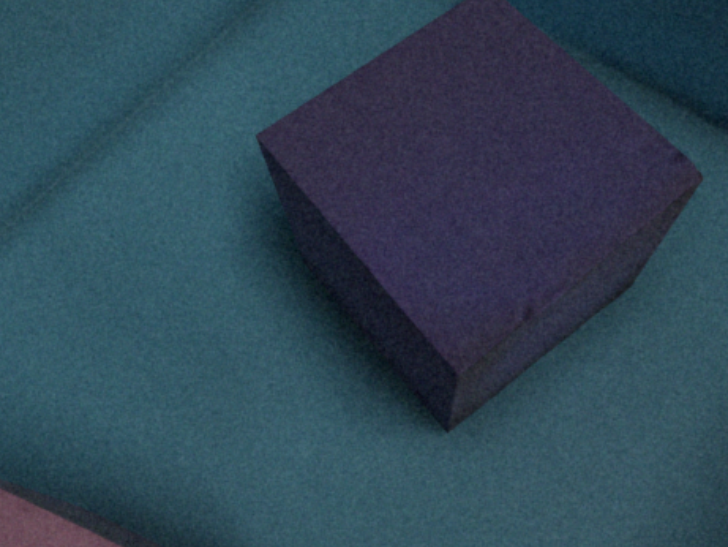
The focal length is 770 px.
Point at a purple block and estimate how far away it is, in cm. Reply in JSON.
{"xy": [465, 135], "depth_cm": 14.9}
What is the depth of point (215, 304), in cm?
20.2
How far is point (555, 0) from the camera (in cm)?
22.3
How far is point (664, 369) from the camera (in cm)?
18.5
